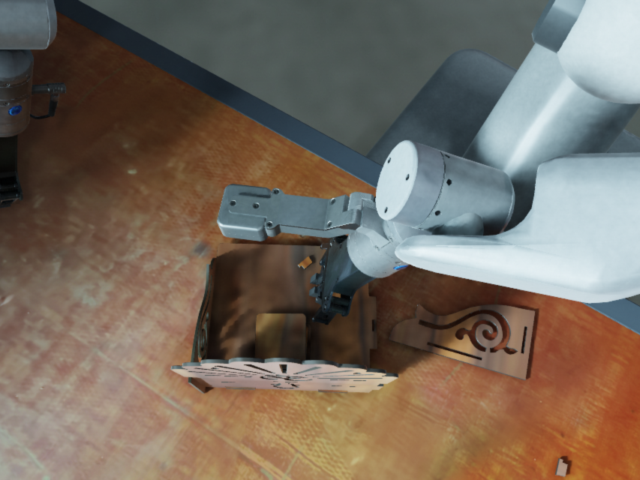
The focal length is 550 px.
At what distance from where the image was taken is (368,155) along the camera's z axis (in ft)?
3.25

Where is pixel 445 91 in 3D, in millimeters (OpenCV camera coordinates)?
(235, -279, 1039)

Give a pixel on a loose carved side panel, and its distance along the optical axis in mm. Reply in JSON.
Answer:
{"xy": [415, 336], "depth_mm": 636}

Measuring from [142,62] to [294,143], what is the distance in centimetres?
25.8

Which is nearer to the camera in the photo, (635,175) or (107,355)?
(635,175)

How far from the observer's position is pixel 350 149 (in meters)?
0.73

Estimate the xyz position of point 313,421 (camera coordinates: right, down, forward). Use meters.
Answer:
(-0.008, 0.199, 0.597)

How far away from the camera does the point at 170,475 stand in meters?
0.57

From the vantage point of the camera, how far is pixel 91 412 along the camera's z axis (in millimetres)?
589

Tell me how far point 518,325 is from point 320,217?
1.061ft

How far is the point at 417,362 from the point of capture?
2.059 feet

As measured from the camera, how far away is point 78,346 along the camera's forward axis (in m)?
0.61

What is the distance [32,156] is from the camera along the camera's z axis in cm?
70.8

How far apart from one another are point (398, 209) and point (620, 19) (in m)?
0.25

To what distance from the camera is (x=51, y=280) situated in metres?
0.64

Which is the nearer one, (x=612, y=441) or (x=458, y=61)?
(x=612, y=441)

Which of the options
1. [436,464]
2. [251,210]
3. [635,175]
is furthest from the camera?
[436,464]

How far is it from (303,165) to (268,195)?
0.26 meters
